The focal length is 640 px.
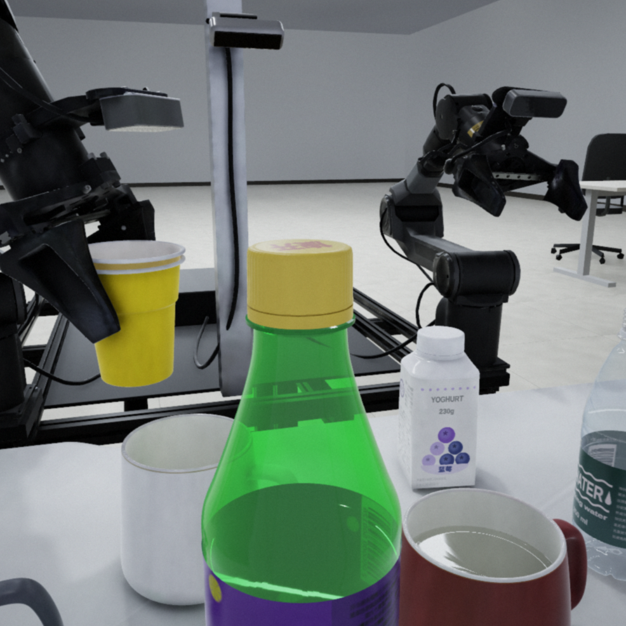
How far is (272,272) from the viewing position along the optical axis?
164 millimetres

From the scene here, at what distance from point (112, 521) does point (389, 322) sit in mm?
805

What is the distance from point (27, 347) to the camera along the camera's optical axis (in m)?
1.093

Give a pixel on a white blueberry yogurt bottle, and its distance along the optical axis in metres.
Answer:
[435, 439], 0.509 metres

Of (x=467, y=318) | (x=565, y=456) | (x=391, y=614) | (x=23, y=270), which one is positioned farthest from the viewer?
(x=467, y=318)

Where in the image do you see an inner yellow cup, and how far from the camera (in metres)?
[132,251], 0.454 metres

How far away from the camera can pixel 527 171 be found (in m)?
0.773

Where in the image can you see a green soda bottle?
(289, 526)

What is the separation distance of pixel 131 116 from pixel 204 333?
0.803 m

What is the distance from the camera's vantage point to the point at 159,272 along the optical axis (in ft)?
1.323

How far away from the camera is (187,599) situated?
385mm

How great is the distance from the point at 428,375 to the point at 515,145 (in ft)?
1.238

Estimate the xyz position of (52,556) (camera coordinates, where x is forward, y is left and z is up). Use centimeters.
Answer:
(43.8, 17.9, -16.7)

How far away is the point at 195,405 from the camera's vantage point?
0.849 meters

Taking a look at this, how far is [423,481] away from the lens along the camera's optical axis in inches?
20.40

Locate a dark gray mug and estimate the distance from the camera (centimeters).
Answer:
(24,593), 29.8 centimeters

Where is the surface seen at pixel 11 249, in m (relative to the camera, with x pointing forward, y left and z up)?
(0.369, 0.174, 0.037)

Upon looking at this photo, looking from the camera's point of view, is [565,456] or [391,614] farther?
[565,456]

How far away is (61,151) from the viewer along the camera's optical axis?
397mm

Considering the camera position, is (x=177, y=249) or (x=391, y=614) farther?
(x=177, y=249)

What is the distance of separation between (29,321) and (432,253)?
0.560m
